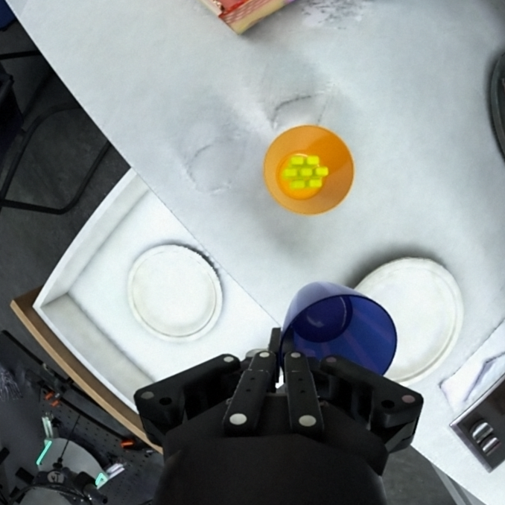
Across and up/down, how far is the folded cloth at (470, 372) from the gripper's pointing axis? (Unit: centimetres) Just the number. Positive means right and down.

29.1, 16.3

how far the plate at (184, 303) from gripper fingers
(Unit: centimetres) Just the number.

36.0

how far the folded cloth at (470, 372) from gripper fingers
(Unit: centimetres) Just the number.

38.0

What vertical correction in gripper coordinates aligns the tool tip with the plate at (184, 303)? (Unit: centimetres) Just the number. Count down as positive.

8.0

